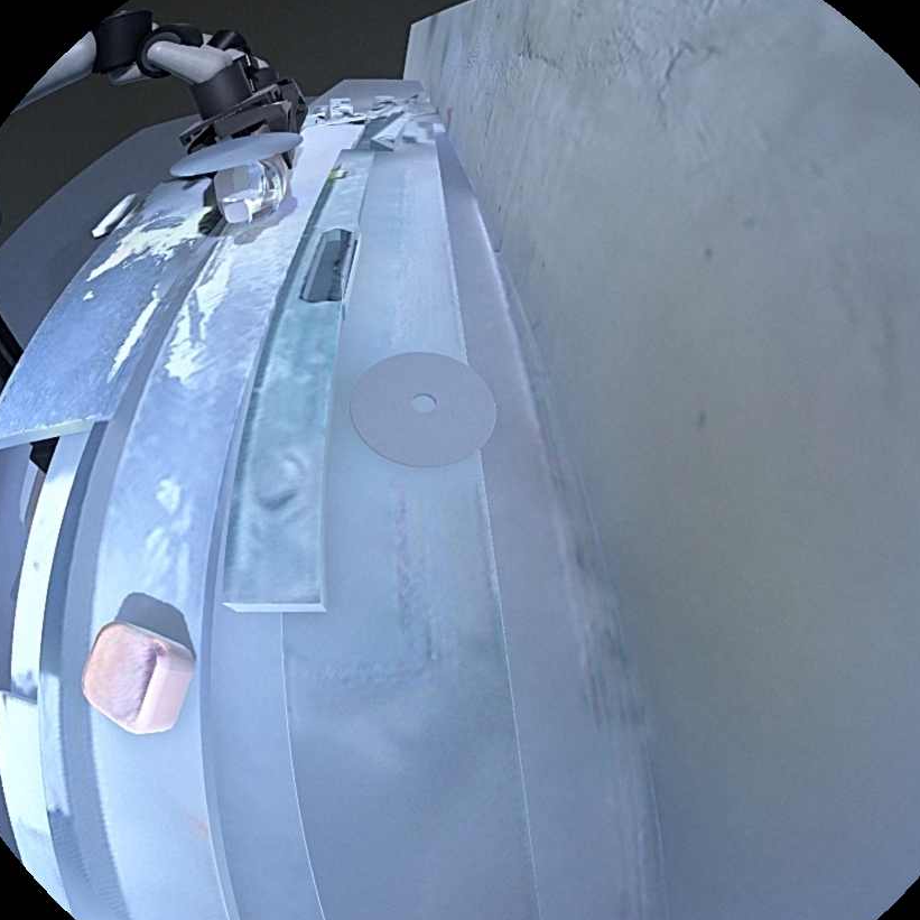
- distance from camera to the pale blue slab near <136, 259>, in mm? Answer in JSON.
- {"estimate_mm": 293}
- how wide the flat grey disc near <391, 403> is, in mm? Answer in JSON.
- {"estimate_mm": 94}
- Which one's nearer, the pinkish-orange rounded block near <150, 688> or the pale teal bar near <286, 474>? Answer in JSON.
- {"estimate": "pinkish-orange rounded block"}
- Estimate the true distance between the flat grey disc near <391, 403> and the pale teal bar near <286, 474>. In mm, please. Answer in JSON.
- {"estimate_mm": 86}
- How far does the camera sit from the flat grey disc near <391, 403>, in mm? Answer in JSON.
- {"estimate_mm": 255}
